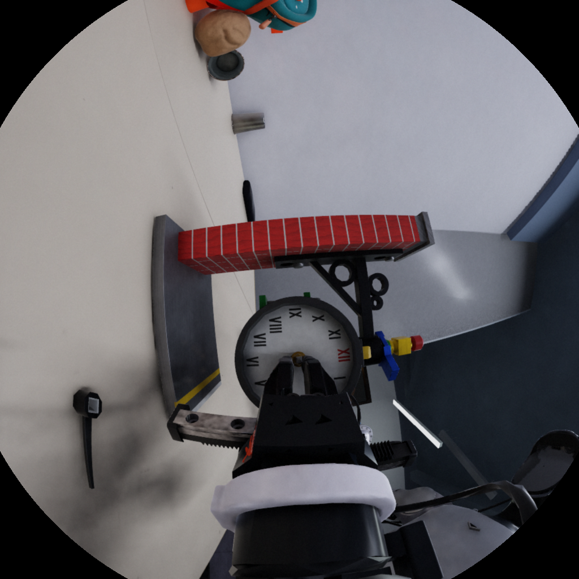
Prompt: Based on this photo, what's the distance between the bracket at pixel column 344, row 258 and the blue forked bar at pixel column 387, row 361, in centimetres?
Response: 9.4 cm.

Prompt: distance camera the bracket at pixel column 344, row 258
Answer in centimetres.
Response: 19.4 cm.

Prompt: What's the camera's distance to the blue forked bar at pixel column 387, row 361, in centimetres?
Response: 17.0 cm.

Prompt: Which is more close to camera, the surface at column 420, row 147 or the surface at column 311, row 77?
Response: The surface at column 311, row 77.

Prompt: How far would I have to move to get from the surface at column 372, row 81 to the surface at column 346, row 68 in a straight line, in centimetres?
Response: 8.2 cm.

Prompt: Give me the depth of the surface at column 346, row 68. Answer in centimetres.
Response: 37.1 cm.

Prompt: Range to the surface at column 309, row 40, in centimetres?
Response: 30.3 cm.

